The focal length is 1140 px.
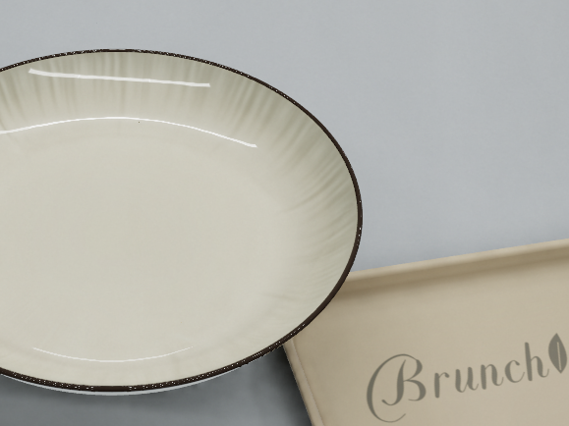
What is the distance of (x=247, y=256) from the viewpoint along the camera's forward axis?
438 millimetres

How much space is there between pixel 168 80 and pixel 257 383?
13.5 cm

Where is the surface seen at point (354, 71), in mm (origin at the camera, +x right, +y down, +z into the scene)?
(38, -79, 635)

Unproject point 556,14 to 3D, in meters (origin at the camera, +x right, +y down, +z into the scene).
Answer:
(0.161, -0.118, 0.691)

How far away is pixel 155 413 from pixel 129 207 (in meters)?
0.085

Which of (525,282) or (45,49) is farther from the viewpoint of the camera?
(45,49)

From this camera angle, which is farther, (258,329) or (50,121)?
(50,121)

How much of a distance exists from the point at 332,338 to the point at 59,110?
15.3 centimetres

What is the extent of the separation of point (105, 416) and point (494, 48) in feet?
1.081

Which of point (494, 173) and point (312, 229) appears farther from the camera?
point (494, 173)

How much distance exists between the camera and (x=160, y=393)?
0.470 m

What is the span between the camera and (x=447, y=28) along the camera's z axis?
0.671 m

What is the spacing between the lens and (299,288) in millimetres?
419

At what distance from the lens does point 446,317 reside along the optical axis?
0.511 meters

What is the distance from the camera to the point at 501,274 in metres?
0.530

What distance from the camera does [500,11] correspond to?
68.9 cm

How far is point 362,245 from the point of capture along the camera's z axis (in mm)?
541
